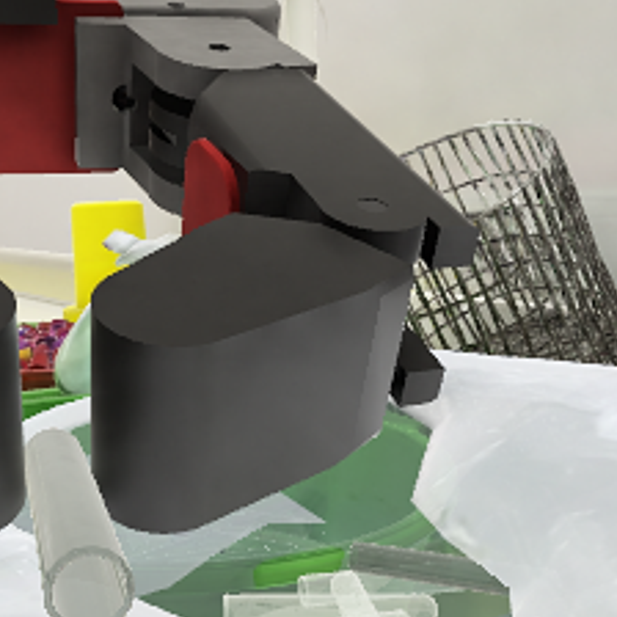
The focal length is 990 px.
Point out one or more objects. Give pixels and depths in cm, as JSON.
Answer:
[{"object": "cylindrical wire basket", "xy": [557, 166], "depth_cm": 54.6}, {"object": "clear test tube", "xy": [72, 530], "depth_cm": 12.7}, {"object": "green plastic basin", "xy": [320, 560], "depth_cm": 36.7}]

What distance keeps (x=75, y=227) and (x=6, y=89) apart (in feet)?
2.460

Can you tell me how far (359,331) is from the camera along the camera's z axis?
0.556ft

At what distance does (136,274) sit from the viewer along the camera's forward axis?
0.528ft

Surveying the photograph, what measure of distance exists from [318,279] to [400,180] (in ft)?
0.147

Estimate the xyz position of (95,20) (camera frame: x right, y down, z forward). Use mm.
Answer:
(-58, -77, 273)

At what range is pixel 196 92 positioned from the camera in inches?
9.97

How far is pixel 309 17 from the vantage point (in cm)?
73.5

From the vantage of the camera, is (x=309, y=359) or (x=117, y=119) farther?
(x=117, y=119)

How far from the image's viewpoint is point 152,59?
261 millimetres

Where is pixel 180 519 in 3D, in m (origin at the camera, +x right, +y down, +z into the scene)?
(-0.021, 0.035, 0.162)

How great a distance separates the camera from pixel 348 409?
178mm

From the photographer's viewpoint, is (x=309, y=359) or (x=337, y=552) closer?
(x=309, y=359)

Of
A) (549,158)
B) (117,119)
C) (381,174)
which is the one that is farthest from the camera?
(549,158)

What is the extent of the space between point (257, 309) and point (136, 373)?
2.2cm

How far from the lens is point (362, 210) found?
7.42 inches

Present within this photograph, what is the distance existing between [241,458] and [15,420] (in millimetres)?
38

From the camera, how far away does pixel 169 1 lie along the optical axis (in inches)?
11.39
